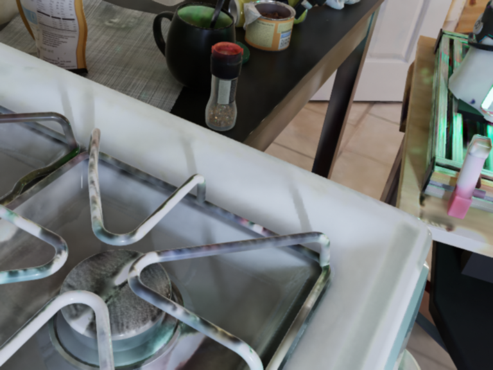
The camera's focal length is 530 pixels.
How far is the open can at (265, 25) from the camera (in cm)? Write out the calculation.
Actual size ≈ 8.7 cm
Edge pixels: (243, 25), (292, 26)
Size in pixels = √((292 − 243)² + (26 − 25)²) = 49 px
Depth = focal length × actual size ÷ size in pixels = 530 × 8.7 ÷ 49 = 94.1 cm
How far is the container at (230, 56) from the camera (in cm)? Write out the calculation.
Actual size ≈ 12.0 cm
Edge pixels: (219, 130), (228, 42)
Size in pixels = √((228 − 219)² + (130 − 42)²) = 88 px
Depth = focal length × actual size ÷ size in pixels = 530 × 12.0 ÷ 88 = 72.3 cm
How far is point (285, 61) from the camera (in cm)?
94.4
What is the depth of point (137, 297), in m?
0.312
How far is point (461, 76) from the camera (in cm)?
85.0
